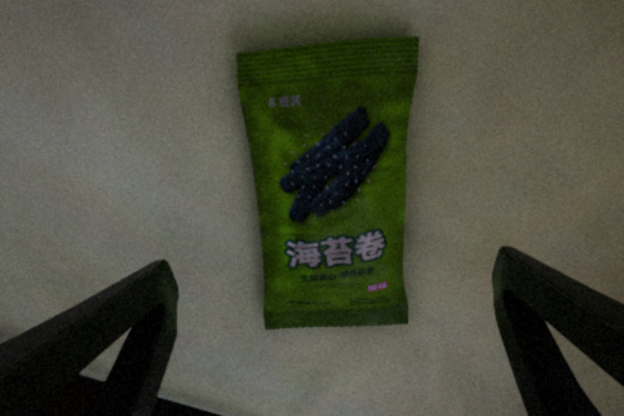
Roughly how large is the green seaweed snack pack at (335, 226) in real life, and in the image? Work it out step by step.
Actual size ≈ 14.7 cm
Edge pixels: (327, 41), (340, 326)
Apparent size = √((340 - 327)² + (326 - 41)²) = 285 px
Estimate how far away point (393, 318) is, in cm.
18.7
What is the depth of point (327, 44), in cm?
13.7
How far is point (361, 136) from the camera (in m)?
0.141
